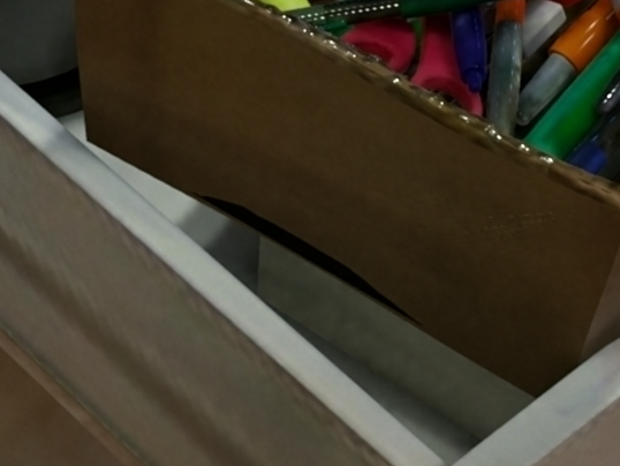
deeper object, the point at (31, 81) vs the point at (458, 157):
the point at (31, 81)
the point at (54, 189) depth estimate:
88.7 cm
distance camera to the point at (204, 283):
84.8 cm
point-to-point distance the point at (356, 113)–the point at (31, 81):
28.0 cm
